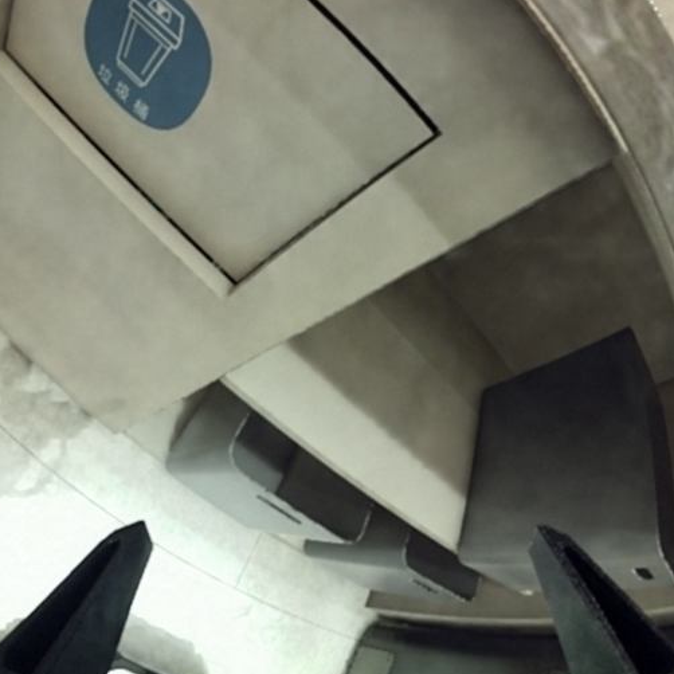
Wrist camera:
<question>Can you tell how far the cabinet at (267, 54) is from the camera, in mm? Format: JSON</question>
<answer>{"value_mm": 173}</answer>
<question>Ranking the gray bin at (586, 402) and the spot at pixel (531, 633) by distance from the camera, which comes out farther? Format: JSON</question>
<answer>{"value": "spot at pixel (531, 633)"}</answer>
<question>How far away does the spot at pixel (224, 571) sit from the point where this was shot, in mm? Format: JSON</question>
<answer>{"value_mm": 751}</answer>
<question>Please tell me the depth of the spot at pixel (512, 349) as seen from the camera. Give it in mm. Format: JSON</question>
<answer>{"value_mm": 839}</answer>
<question>Please give distance of the spot at pixel (388, 587) from the gray bin at (586, 402). Give it in mm. Format: JSON</question>
<answer>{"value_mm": 559}</answer>
<question>distance the spot at pixel (0, 398) and the cabinet at (267, 54)
Give it in mm. Format: JSON</question>
<answer>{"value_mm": 726}</answer>
